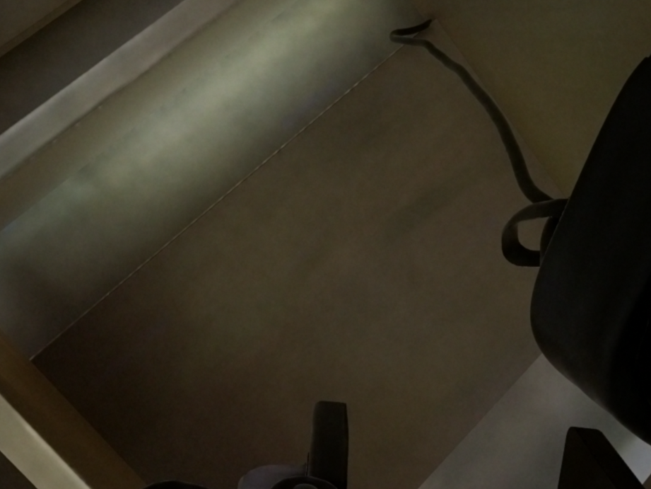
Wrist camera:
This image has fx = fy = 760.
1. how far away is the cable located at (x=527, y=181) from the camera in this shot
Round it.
About 32 centimeters.
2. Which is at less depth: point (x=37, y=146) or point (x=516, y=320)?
Point (x=37, y=146).
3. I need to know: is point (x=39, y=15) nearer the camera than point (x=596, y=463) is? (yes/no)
No.
